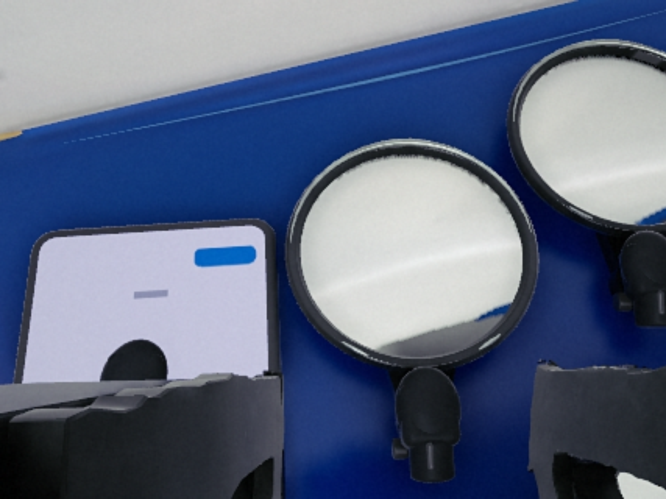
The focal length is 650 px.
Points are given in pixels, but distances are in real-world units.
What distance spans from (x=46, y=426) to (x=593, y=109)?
233mm

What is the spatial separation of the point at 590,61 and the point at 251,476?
0.213 meters

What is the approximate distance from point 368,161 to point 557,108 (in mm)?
71

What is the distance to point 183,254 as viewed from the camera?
21.1 cm

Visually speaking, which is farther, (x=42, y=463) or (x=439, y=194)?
(x=439, y=194)

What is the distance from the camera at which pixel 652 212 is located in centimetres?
21.2

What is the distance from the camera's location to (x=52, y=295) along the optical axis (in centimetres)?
20.5

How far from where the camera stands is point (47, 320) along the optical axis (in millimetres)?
202

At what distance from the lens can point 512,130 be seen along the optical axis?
0.223 m

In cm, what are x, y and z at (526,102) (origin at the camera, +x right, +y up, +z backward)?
(6.9, 5.3, -23.1)

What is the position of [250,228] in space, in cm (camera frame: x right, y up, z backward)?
(-2.7, 0.7, -21.4)

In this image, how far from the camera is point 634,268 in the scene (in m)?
0.198

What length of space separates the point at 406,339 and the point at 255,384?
135 millimetres

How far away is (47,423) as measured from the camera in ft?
0.088

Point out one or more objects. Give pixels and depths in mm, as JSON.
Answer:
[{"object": "round mirror", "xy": [414, 259], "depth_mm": 204}]

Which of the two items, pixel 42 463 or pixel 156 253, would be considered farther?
pixel 156 253

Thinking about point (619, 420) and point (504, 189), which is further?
point (504, 189)

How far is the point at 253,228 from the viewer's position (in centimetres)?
21.4
